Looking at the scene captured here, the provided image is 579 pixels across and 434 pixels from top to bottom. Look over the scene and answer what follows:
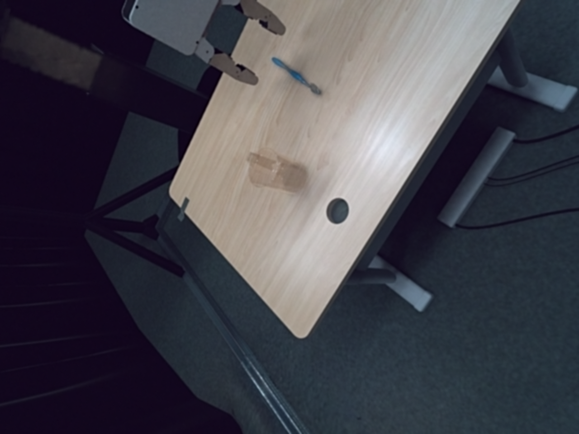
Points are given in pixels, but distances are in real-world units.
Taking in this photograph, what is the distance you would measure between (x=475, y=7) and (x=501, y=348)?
2.946 feet

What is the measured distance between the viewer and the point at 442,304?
3.979ft

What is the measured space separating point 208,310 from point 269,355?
0.381 metres

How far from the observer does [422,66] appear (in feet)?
2.194

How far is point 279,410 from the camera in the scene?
1.498 metres

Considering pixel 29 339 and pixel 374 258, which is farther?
pixel 29 339

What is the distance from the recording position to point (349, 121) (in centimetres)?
74.7

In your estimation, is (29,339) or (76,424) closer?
(76,424)

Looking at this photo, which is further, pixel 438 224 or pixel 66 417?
pixel 66 417

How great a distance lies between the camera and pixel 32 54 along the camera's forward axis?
1028 millimetres

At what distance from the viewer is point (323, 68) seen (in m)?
0.805

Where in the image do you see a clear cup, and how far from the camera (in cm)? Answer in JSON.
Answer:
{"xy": [272, 177], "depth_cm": 80.8}

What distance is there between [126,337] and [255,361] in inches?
35.37

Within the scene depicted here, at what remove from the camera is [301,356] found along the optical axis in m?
1.521

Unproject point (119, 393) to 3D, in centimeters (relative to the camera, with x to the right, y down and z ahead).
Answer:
(-75.6, 78.5, 173.9)

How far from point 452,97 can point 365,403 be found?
42.75 inches

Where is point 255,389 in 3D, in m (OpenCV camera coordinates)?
(-0.142, 0.725, 1.649)

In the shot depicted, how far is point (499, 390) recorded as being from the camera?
1.088 metres
